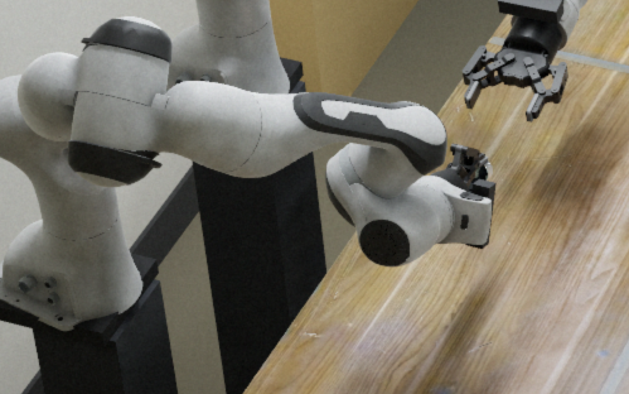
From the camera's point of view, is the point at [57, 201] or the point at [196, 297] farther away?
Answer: The point at [196, 297].
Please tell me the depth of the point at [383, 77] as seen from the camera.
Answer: 20.9 ft.
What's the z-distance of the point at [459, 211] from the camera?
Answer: 14.1 ft.
